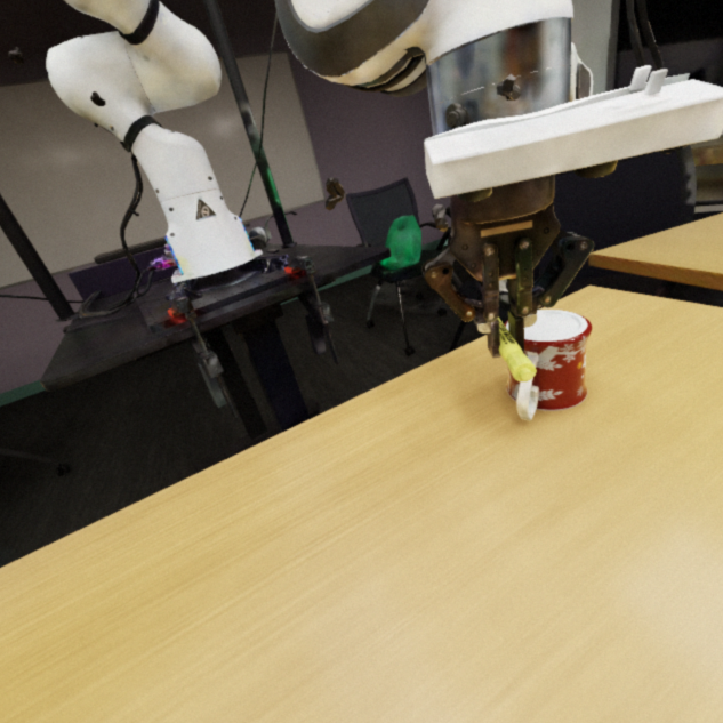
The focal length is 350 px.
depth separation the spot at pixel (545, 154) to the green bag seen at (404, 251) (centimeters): 195
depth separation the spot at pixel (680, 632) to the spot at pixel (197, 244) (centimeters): 41
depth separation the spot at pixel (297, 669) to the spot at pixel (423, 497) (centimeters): 10
